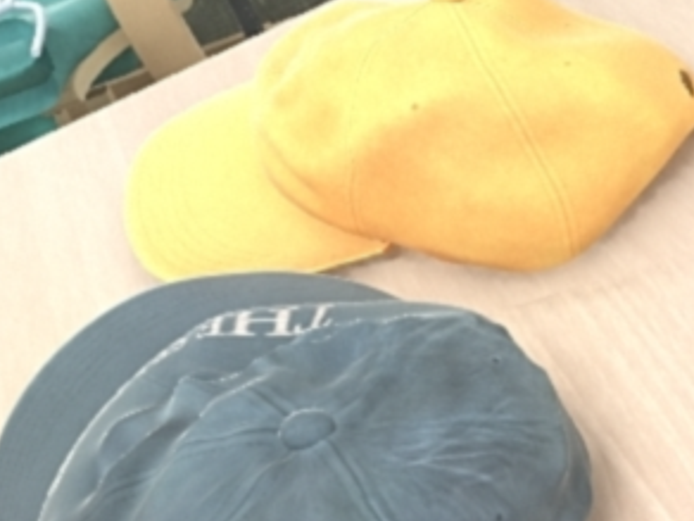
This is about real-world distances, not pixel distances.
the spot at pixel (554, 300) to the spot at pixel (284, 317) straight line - 116 mm.
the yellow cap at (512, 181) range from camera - 532 mm.
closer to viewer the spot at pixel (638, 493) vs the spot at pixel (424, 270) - The spot at pixel (638, 493).
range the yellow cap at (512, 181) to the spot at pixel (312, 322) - 106 mm.
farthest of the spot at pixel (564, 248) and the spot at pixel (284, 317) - The spot at pixel (564, 248).
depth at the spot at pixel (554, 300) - 537 mm.
